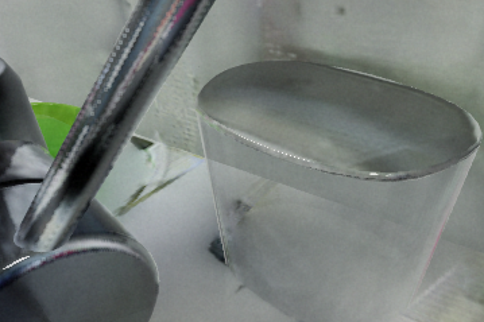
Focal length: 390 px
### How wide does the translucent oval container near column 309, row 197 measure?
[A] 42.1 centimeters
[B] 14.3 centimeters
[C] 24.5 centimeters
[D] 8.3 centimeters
D

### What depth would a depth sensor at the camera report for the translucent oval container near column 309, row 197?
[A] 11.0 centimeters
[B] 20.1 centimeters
A

